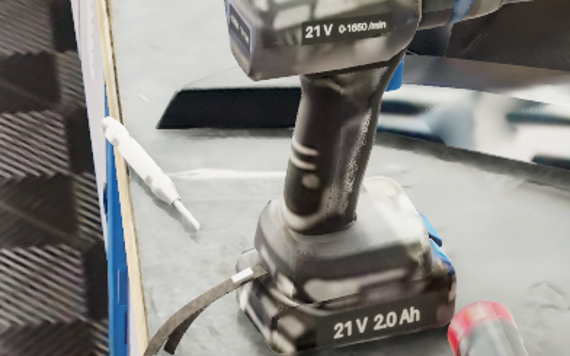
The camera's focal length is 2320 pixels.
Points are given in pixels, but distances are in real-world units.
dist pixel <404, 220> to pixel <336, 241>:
0.04 m.
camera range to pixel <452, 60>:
1.49 m.
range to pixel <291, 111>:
1.45 m.
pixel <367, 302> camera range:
1.27 m.
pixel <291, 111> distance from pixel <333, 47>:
0.28 m.
